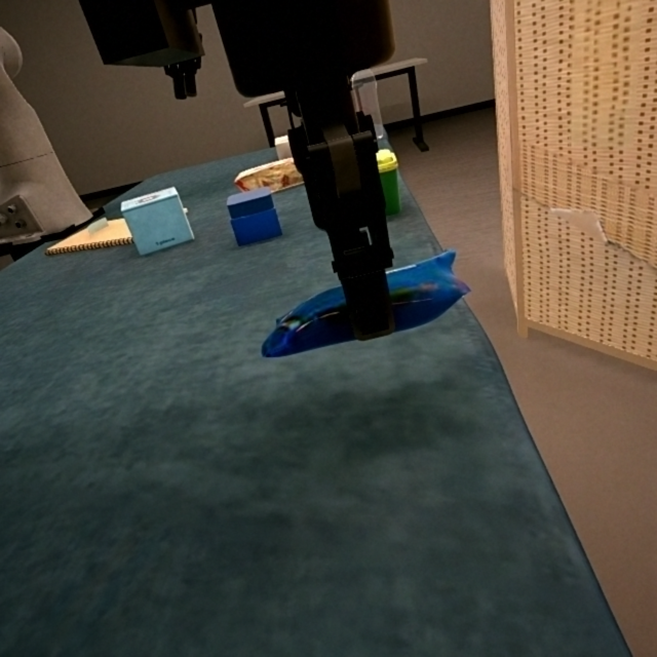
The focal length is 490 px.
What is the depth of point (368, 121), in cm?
22.2
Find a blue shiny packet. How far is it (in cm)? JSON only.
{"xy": [416, 285], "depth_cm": 26.2}
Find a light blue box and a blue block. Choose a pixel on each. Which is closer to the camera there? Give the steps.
Light blue box: at (167, 220), depth ≈ 71.8 cm
Blue block: at (247, 217), depth ≈ 64.1 cm
Compare the depths: 64.1 < 71.8
Closer: blue block
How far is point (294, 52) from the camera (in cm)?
19.1
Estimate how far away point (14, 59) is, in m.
0.94
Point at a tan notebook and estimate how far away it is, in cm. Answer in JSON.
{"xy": [104, 237], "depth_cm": 85.2}
